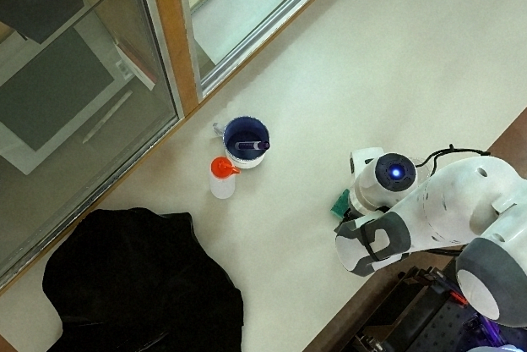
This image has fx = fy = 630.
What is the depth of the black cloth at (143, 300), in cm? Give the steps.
True size ≈ 39.2 cm
Endpoints: (43, 291), (243, 310)
Size in pixels = sqrt((243 - 43)^2 + (310 - 291)^2) = 201 px
Depth = focal length * true size / size in pixels = 630 * 39.2 / 201 = 122.9 cm
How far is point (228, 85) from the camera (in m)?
1.402
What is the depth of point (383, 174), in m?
1.032
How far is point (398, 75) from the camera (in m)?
1.455
